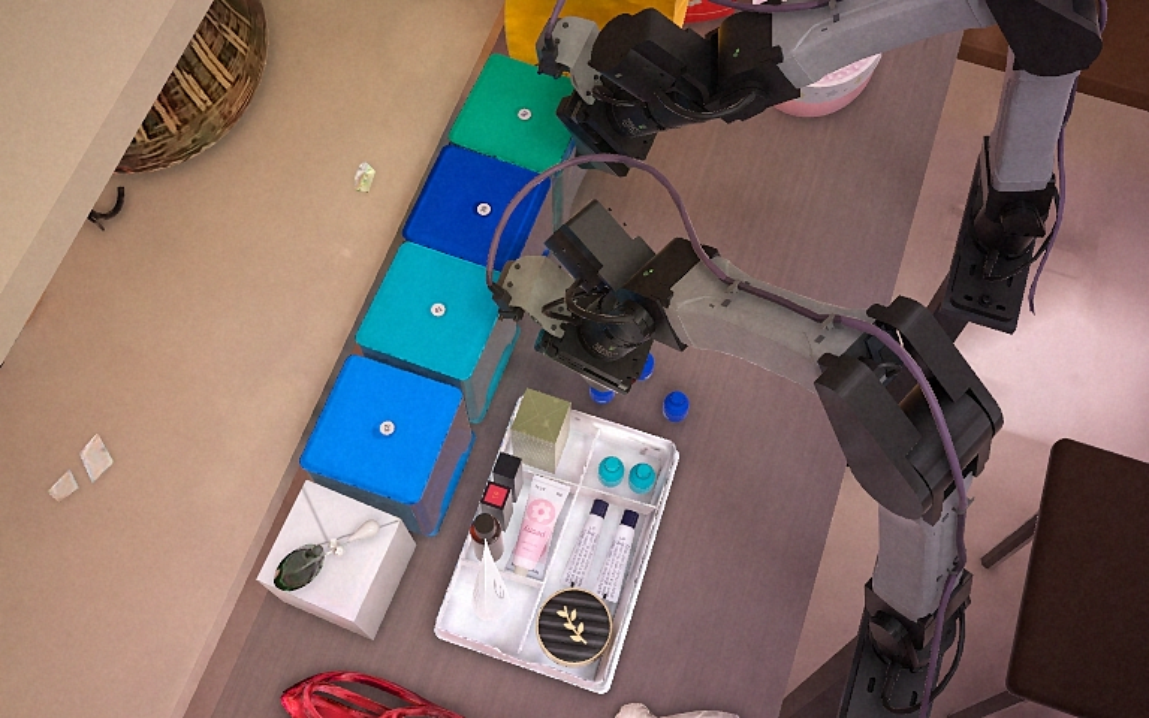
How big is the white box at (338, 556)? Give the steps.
Actual size ≈ 11.9 cm
Edge pixels: (312, 614), (363, 502)
Apparent size = √((363 − 312)² + (614 − 502)²) = 123 px
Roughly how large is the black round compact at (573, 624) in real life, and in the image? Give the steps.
Actual size ≈ 7.5 cm
Edge pixels: (573, 588), (573, 668)
Apparent size = 668 − 588 = 80 px
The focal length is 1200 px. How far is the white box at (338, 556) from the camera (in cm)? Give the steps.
Distance from the camera = focal length × actual size / apparent size = 1200 × 11.9 / 123 = 116.1 cm
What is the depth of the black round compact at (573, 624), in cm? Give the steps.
Distance from the camera = focal length × actual size / apparent size = 1200 × 7.5 / 80 = 112.5 cm
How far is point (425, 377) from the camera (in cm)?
114.5
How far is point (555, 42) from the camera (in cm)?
112.7
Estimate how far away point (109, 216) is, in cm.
126.7
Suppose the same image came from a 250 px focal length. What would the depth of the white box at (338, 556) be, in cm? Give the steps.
Distance from the camera = focal length × actual size / apparent size = 250 × 11.9 / 123 = 24.2 cm
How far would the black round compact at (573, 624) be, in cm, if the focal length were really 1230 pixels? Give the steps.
Distance from the camera = focal length × actual size / apparent size = 1230 × 7.5 / 80 = 115.3 cm
